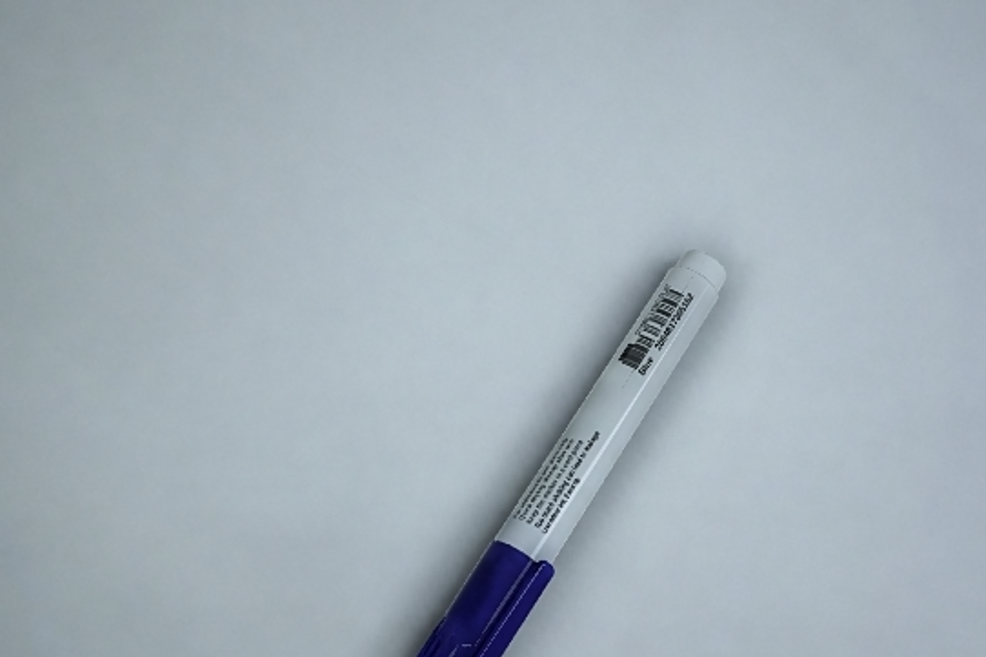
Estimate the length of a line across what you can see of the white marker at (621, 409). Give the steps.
Actual span ≈ 1.4 cm
Endpoints: (591, 390), (640, 421)
Span in the image = √((640 - 591)² + (421 - 390)²) = 58 px
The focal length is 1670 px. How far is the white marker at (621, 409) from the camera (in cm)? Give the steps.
Distance = focal length · actual span / span in the image = 1670 · 1.4 / 58 = 40.3 cm
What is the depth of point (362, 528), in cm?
40.7
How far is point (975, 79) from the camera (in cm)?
47.9
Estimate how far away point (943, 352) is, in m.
0.458
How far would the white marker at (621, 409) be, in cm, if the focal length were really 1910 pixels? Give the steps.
Distance = focal length · actual span / span in the image = 1910 · 1.4 / 58 = 46.1 cm
